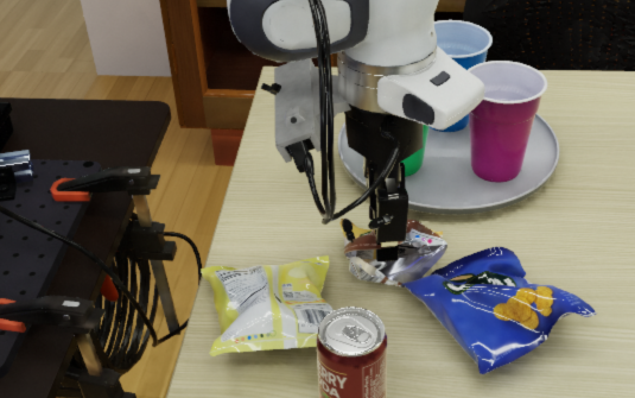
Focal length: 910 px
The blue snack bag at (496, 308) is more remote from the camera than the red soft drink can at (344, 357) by 126 mm.
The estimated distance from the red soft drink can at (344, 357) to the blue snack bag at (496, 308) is 193 mm.
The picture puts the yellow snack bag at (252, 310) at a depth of 818 mm.
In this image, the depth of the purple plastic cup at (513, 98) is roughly 1050 mm.
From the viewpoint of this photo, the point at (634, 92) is 1208 mm away.
